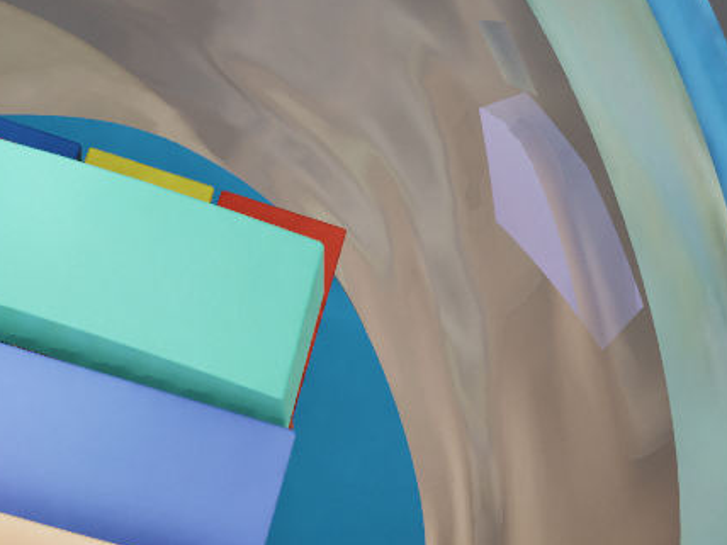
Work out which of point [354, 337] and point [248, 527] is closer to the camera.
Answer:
point [248, 527]
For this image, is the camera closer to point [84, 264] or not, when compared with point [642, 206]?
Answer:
no
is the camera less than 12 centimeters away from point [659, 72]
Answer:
no
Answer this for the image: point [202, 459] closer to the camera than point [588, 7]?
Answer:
no
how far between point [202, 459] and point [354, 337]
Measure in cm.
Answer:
16.2 centimeters
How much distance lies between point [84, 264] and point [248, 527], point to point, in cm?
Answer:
6.8 centimeters
